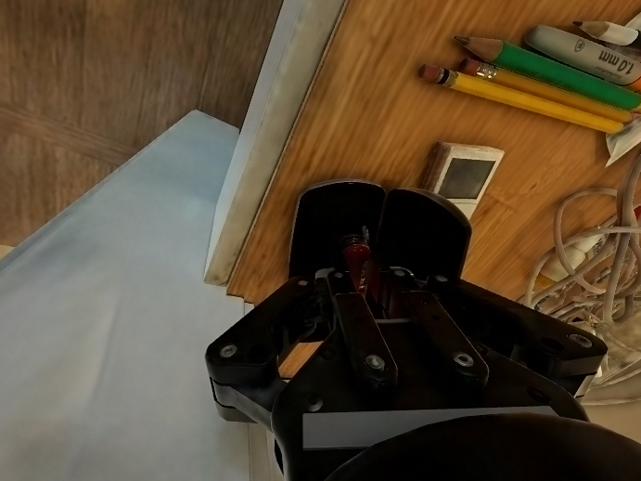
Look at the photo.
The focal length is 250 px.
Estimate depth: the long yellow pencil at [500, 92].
14.8 cm

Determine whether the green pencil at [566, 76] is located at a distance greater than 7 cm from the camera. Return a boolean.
True

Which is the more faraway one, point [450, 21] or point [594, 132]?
Point [594, 132]

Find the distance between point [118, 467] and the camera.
9.1 cm

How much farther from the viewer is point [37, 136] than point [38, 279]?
51.2 cm

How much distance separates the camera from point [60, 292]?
12.9 cm

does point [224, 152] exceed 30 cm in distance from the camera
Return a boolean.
True

